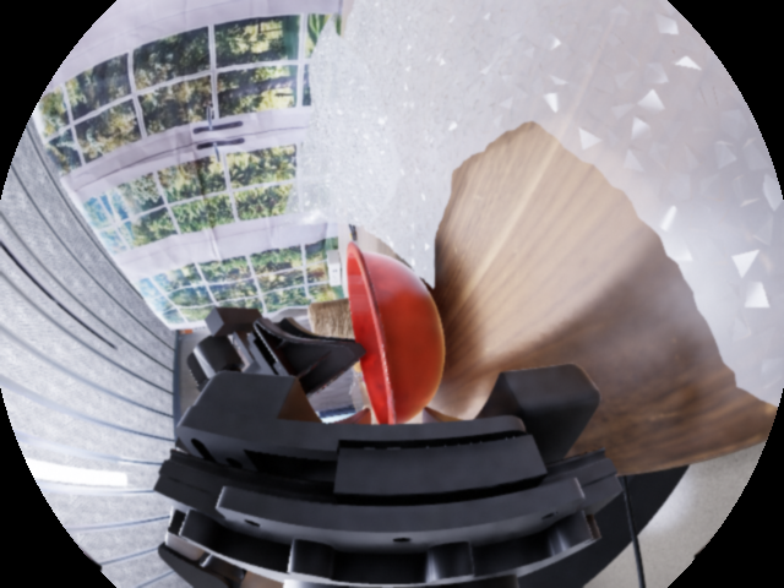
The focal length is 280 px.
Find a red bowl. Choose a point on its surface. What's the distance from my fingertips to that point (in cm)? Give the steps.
Where the fingertips would meet: at (396, 413), depth ~ 15.1 cm
Red bowl: at (395, 382), depth ~ 15.6 cm
Ahead = object depth - fingertip depth = 15.6 - 15.1 = 0.5 cm
Right of the fingertips ~ -0.1 cm
Down from the fingertips ~ -1.7 cm
Total distance = sqrt(ahead**2 + right**2 + down**2) = sqrt(0.5**2 + (-0.1)**2 + (-1.7)**2) = 1.8 cm
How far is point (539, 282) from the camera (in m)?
0.10
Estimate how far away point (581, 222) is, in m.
0.07
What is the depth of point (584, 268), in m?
0.07
